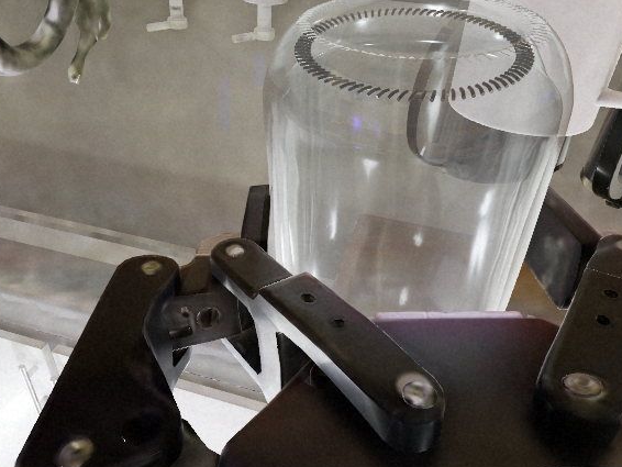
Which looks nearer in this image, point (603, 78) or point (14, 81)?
point (603, 78)

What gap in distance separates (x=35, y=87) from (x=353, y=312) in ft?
3.257

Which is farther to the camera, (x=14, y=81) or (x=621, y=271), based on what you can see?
(x=14, y=81)

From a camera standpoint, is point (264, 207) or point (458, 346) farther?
point (264, 207)

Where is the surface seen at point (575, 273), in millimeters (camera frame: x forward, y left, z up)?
(129, -68, -10)

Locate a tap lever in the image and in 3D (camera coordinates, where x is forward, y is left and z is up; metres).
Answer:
(87, 39), at (0.689, 0.309, 0.268)

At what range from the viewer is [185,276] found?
119 mm

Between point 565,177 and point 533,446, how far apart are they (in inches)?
29.52

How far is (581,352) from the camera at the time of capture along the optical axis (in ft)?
0.274

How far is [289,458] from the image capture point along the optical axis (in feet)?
0.236

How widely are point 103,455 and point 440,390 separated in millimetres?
50

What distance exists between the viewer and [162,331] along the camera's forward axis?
105 mm

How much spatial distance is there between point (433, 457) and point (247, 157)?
32.02 inches

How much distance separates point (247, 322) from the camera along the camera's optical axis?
12.2cm

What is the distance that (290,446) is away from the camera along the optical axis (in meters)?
0.074

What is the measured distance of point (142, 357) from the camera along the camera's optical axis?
0.086m

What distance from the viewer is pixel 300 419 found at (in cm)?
7.8

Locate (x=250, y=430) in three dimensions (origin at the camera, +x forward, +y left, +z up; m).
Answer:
(0.076, 0.009, -0.030)
